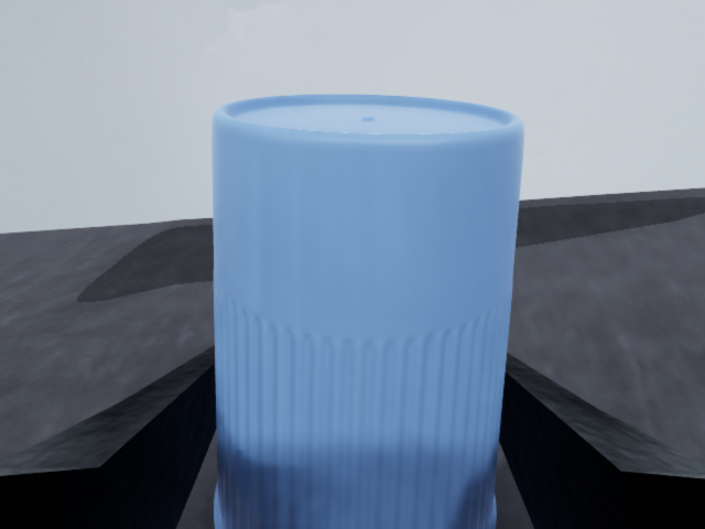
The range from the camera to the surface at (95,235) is 45.4 cm.
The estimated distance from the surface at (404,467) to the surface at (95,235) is 47.7 cm.
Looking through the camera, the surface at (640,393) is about 22.6 cm away.
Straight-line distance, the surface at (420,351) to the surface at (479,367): 1.6 cm.
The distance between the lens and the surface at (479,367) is 7.8 cm.
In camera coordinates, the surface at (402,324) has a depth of 6.7 cm.
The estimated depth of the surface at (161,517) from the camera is 9.0 cm.
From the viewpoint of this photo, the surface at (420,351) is 6.9 cm away.
